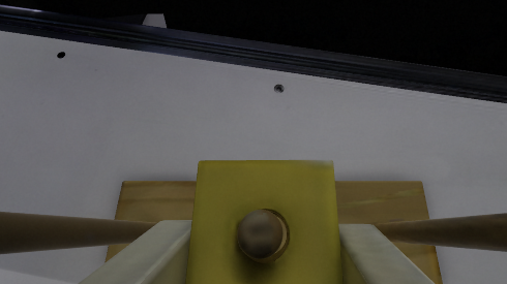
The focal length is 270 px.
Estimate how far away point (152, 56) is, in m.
0.322
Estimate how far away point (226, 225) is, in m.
0.089
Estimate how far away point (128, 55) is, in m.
0.322
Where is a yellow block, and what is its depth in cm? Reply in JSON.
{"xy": [291, 188], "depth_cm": 9.4}
